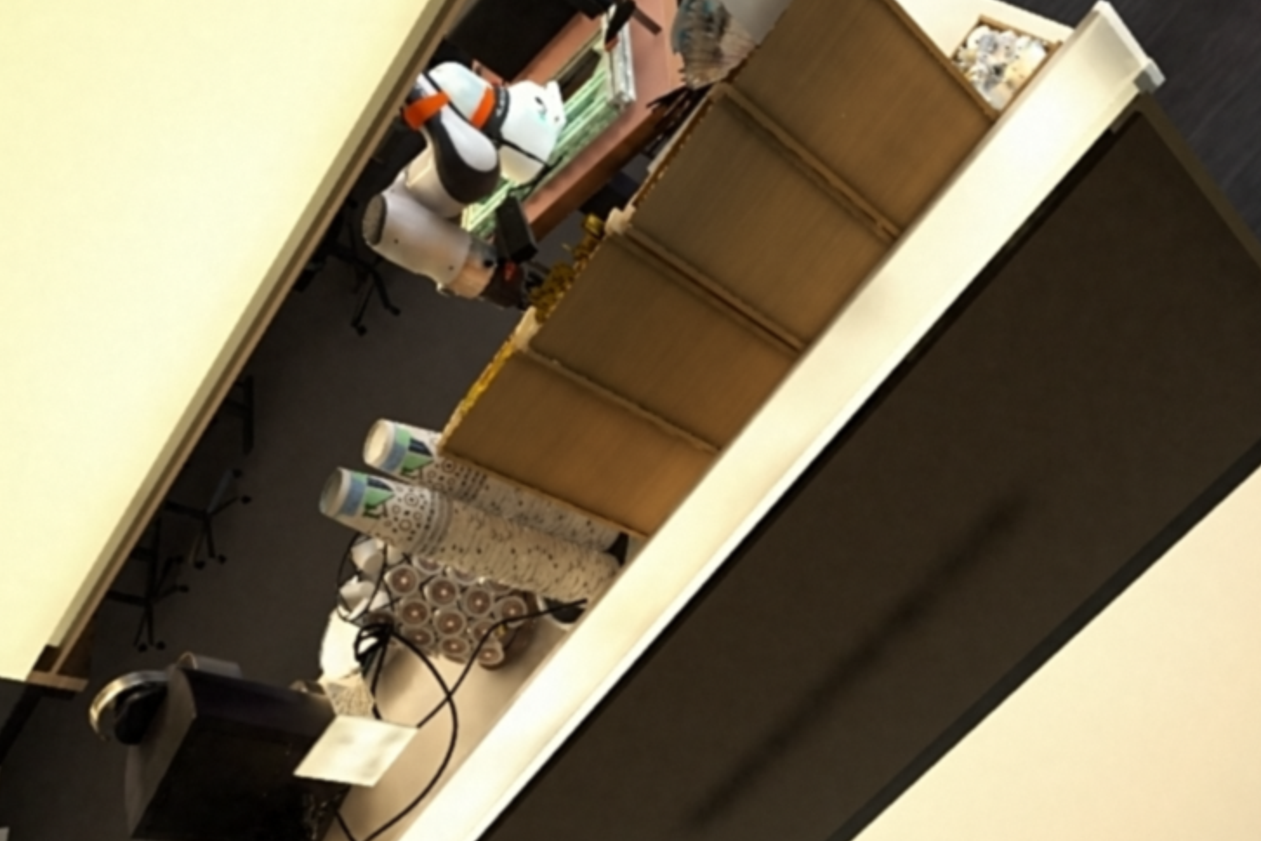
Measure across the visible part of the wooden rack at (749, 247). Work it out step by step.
Real size ≈ 16.3 cm
Opposite edges: (703, 284), (805, 162)
Apparent size = sqrt((805 - 703)^2 + (284 - 162)^2) = 159 px
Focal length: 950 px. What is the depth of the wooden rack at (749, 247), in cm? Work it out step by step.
Depth = focal length * real size / apparent size = 950 * 16.3 / 159 = 97.4 cm
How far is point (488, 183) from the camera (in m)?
1.298
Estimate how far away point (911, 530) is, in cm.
138.1
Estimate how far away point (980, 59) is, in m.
1.121
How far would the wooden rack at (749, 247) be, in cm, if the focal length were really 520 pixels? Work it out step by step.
Depth = focal length * real size / apparent size = 520 * 16.3 / 159 = 53.3 cm
